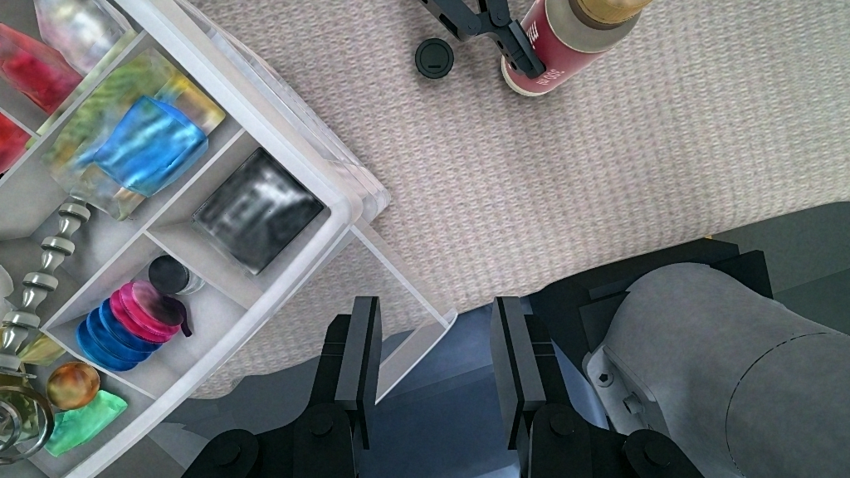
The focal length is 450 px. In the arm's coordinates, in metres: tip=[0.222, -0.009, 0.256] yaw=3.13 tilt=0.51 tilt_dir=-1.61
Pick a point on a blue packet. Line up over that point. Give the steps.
Blue packet: pixel (153, 119)
Going straight down, the gripper lands at: (423, 230)
Error right in the picture ≈ -0.106 m
Error up in the picture ≈ 0.068 m
Picture right, in the arm's axes = (cos(yaw), sin(yaw)) = (cos(3.13), sin(3.13)) = (-1.000, 0.012)
Picture up, in the arm's axes = (-sin(yaw), cos(yaw)) = (-0.012, -1.000)
Move = error right · picture right + error up · picture up = -0.106 · (-1.000, 0.012) + 0.068 · (-0.012, -1.000) = (0.105, -0.069) m
Goal = tip + move = (0.222, -0.009) + (0.105, -0.069) = (0.327, -0.078) m
Length of the move = √(0.105² + (-0.069)²) = 0.126 m
Already lined up (within 0.02 m)? 0.126 ≥ 0.02, so no
